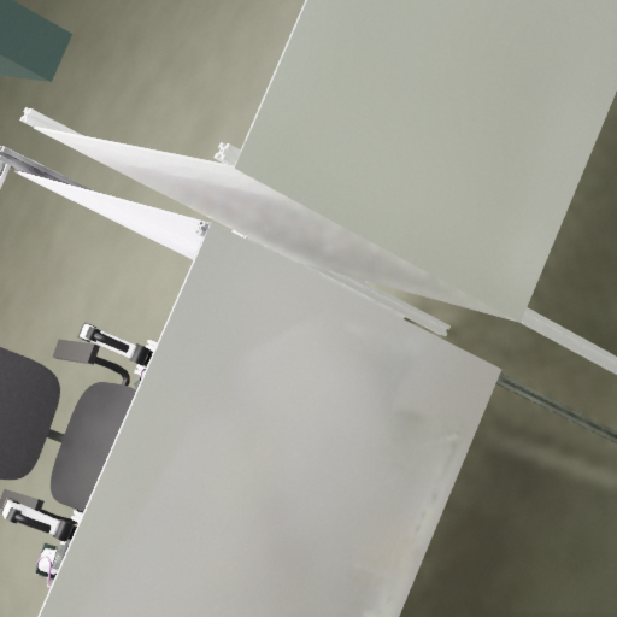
Operator: What's the distance to the spot at <285, 581> from the camera position?
Robot: 13.4 ft
Operator: What's the distance to the spot at <319, 456> from the camera position?
Robot: 13.3 ft
Operator: What's the distance to the spot at <171, 523> from the camera position?
Robot: 12.7 ft
Operator: What's the distance to the spot at <28, 164> from the camera position?
Robot: 15.2 ft
Operator: What's the distance to the spot at <387, 479> from the camera position?
Robot: 13.8 ft
Operator: What's the distance to the spot at <87, 192> from the camera position?
Robot: 14.0 ft
Operator: Tell me the distance from the viewpoint to the spot at <211, 358>.
Robot: 12.6 ft
Operator: How much is the distance from the spot at <171, 523> to the spot at <28, 164>?
Robot: 4.1 ft
